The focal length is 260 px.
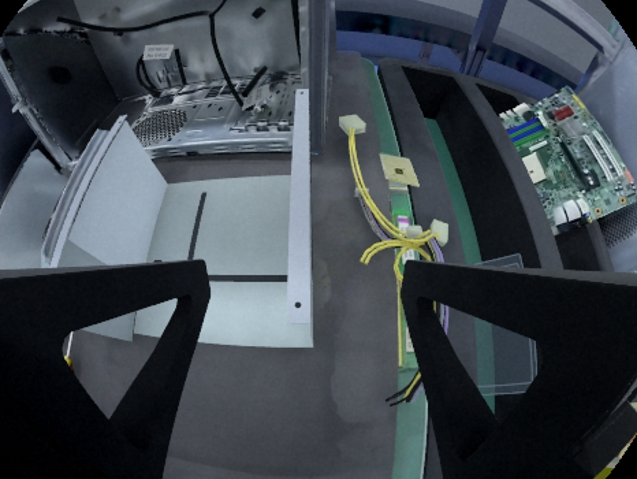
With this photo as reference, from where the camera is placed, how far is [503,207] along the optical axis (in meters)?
0.260

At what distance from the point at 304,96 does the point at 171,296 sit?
0.125m

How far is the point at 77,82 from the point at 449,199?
49.7 cm

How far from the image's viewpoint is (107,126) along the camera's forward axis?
0.264 meters

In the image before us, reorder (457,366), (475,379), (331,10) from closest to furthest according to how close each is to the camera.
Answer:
(457,366) < (475,379) < (331,10)

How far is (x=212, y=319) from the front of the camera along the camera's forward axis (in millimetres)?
163

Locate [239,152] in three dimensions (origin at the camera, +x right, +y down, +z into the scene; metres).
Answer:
(-0.072, -0.080, 0.223)

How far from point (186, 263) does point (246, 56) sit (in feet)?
1.051

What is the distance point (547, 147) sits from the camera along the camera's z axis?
277 mm

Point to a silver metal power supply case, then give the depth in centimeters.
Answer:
(144, 210), 17.9 centimeters

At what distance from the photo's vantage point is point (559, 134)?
0.859 ft

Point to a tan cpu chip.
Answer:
(405, 173)

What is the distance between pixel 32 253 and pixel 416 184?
418 millimetres

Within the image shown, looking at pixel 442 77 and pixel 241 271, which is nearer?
pixel 241 271

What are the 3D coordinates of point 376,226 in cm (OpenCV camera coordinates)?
(4.1, -0.9, 18.0)

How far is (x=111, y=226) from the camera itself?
138mm

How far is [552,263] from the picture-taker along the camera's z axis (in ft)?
0.630

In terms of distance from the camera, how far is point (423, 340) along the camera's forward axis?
0.066 metres

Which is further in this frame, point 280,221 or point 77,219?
point 280,221
